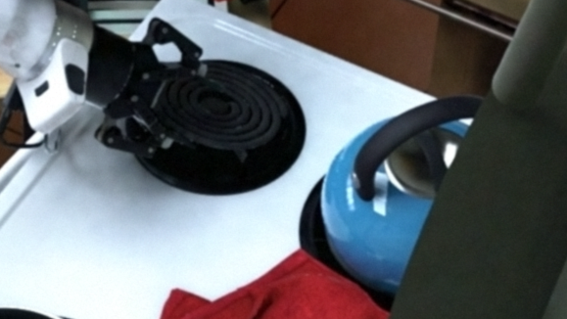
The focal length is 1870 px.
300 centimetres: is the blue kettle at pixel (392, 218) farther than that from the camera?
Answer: no
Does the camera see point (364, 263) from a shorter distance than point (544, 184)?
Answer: no
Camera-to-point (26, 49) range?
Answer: around 179 centimetres
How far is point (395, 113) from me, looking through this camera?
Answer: around 204 centimetres
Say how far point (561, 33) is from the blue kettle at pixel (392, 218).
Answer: around 103 centimetres
